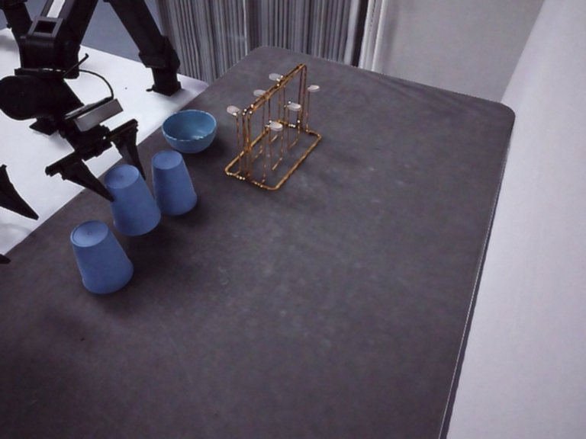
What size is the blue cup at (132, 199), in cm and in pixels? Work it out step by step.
Physical size ≈ 12.7 cm
Edge pixels: (124, 164), (141, 234)
Size in the image = √((141 − 124)² + (234 − 164)²) = 72 px
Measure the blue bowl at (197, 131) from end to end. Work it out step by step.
Physical size ≈ 11.9 cm
Edge pixels: (162, 131), (215, 131)
Size in the image = 215 − 162 = 53 px
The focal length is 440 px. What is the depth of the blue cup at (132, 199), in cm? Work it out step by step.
Depth = focal length × physical size ÷ size in the image = 440 × 12.7 ÷ 72 = 77.6 cm
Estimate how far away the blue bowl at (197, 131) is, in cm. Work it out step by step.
Depth = focal length × physical size ÷ size in the image = 440 × 11.9 ÷ 53 = 98.8 cm
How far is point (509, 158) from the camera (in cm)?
99.1
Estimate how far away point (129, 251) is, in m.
0.799
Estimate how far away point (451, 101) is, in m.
1.190
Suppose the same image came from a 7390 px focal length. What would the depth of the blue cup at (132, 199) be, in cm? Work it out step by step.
Depth = focal length × physical size ÷ size in the image = 7390 × 12.7 ÷ 72 = 1303.5 cm
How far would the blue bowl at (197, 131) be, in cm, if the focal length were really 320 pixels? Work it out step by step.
Depth = focal length × physical size ÷ size in the image = 320 × 11.9 ÷ 53 = 71.8 cm
